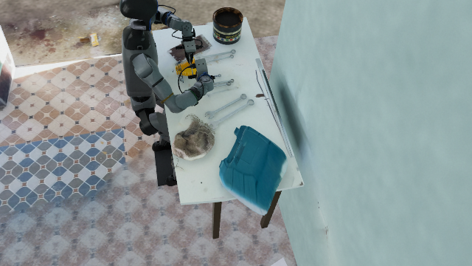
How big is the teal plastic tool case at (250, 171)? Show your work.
True size ≈ 28.7 cm
Edges: (238, 200), (266, 137)
Size in the image = √((266 - 238)² + (200 - 137)²) = 69 px
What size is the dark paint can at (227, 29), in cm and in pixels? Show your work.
True size ≈ 19.3 cm
Edges: (227, 6), (227, 45)
Size in the image = 45 - 6 = 39 px
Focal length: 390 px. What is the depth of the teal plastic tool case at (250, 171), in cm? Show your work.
Depth = focal length · true size / size in the image = 390 · 28.7 / 69 = 162.2 cm
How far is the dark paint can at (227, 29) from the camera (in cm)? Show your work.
Depth = focal length · true size / size in the image = 390 · 19.3 / 39 = 193.0 cm
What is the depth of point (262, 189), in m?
1.51
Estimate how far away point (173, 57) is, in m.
1.93
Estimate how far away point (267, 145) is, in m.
1.59
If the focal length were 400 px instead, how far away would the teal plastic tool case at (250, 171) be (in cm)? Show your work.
Depth = focal length · true size / size in the image = 400 · 28.7 / 69 = 166.4 cm
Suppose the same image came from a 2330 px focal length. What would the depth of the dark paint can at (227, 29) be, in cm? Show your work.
Depth = focal length · true size / size in the image = 2330 · 19.3 / 39 = 1153.1 cm
